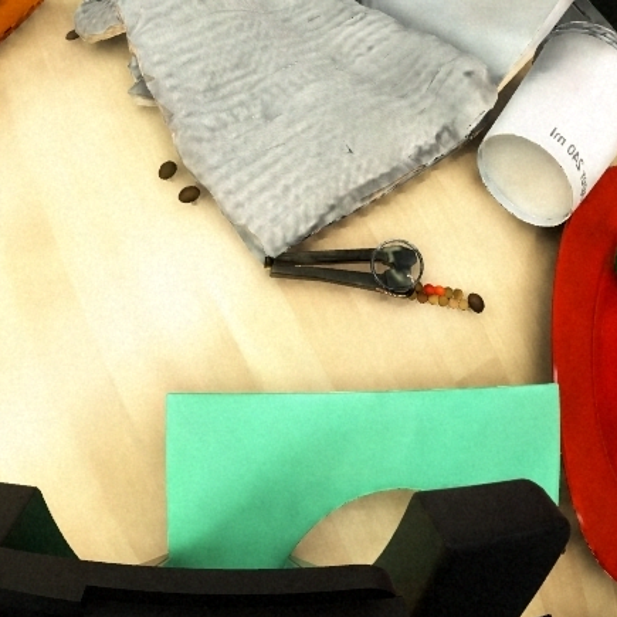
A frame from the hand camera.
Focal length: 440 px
Is the black clip at x=402, y=274 to the gripper's left or to its right?
right
Is the white cup at x=525, y=172 located on the left relative to the gripper in this image? Write 1 for yes and 0 for no.
0
Based on this wrist cam shot, is the grey cloth at x=396, y=98 left of where the TCP is now? Write 1 for yes and 0 for no.
0
Tell me whether the jaws would still fall short of the black clip at x=402, y=274 once pushed 5 centimeters along their axis. Write 1 for yes and 0 for no.
1
For the hand to aim right at the white cup at x=525, y=172, up or down according to its camera?
up
Report the grey cloth at x=396, y=98's offset above or below the gripper's aim line in the end effector's frame.
17 centimeters up
